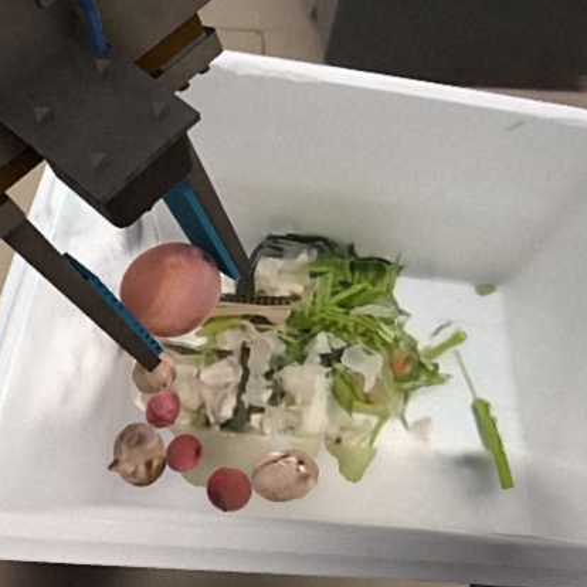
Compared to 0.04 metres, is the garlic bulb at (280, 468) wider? yes
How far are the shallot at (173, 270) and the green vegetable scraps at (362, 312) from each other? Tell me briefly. Approximately 0.517 metres.
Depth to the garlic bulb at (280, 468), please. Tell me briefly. About 0.600 metres from the camera.
